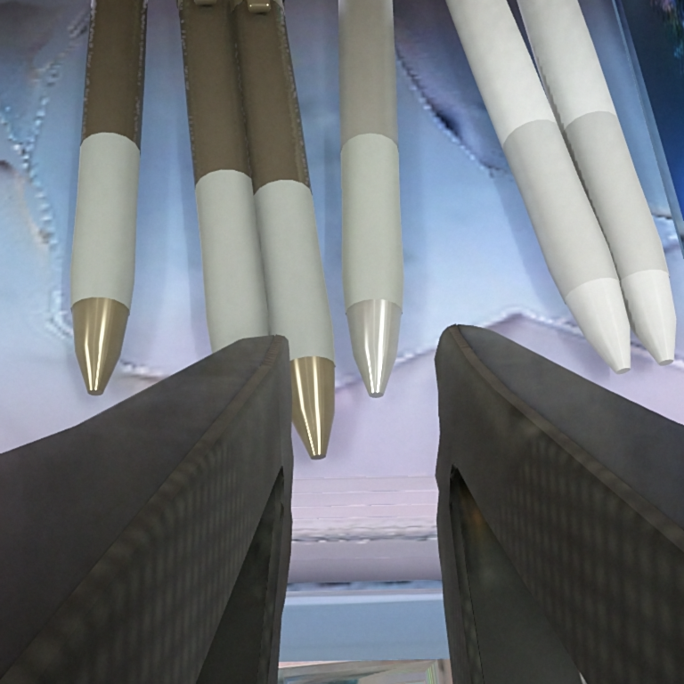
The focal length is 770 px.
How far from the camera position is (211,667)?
0.059 m

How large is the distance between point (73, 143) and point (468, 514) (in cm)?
12.0

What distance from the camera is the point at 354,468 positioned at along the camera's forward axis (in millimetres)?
122

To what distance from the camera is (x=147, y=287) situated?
5.42 inches

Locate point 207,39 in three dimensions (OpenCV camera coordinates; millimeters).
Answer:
(-27, -60, 153)

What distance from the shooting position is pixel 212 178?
0.137 metres

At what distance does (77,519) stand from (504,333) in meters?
0.111

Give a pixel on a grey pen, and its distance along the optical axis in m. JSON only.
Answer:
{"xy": [374, 20], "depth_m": 0.156}

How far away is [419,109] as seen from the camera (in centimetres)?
15.8

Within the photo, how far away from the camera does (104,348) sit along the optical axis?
124 millimetres

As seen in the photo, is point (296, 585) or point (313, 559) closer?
point (296, 585)

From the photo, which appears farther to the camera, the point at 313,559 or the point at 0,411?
the point at 313,559

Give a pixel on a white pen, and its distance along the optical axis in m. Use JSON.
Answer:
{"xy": [591, 289], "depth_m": 0.128}

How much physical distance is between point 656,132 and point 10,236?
5.12 inches

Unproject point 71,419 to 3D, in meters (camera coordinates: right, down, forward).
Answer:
(-0.044, 0.013, 0.126)

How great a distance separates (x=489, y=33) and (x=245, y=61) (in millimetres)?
49

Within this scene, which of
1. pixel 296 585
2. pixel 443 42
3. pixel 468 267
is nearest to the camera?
pixel 296 585

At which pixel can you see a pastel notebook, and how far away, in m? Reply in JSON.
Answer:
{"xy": [425, 495], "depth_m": 0.131}

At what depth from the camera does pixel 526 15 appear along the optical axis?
0.163m

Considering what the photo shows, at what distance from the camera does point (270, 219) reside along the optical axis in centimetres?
13.4
